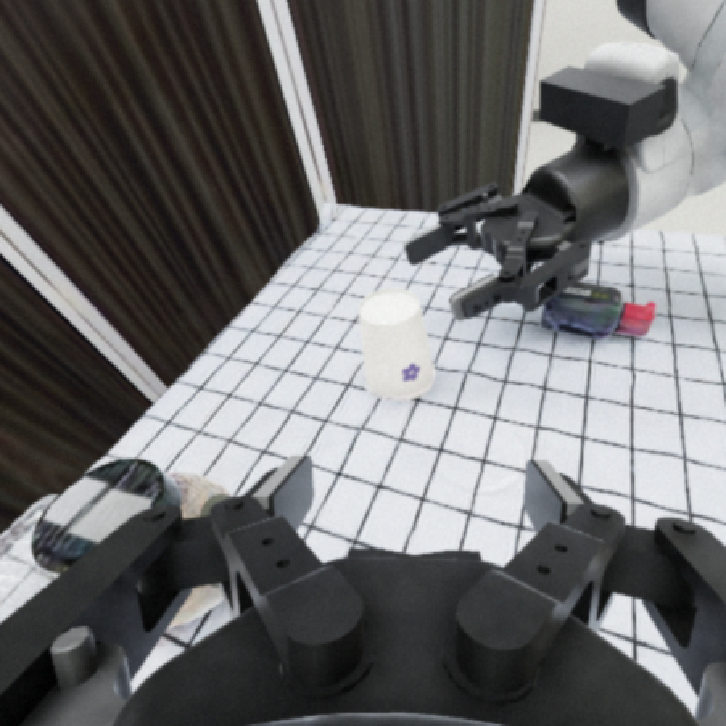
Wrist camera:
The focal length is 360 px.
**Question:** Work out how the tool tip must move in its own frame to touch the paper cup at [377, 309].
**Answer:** The hand-frame displacement from the fingertips to the paper cup at [377, 309] is 3.8 centimetres left, 7.0 centimetres up and 17.8 centimetres forward.

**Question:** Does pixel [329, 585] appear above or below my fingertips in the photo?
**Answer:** In the photo, pixel [329, 585] is below the fingertips.

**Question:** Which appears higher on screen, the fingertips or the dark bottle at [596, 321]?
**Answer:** In the image, the dark bottle at [596, 321] appears higher than the fingertips.

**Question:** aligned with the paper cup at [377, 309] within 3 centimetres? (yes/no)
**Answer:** No.

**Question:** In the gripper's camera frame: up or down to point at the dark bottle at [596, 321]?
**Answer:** For the fingers to point right at the dark bottle at [596, 321], the wrist-cam view says move up.

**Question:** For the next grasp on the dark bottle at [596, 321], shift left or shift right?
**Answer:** From the hand's current position, the dark bottle at [596, 321] is to the right.

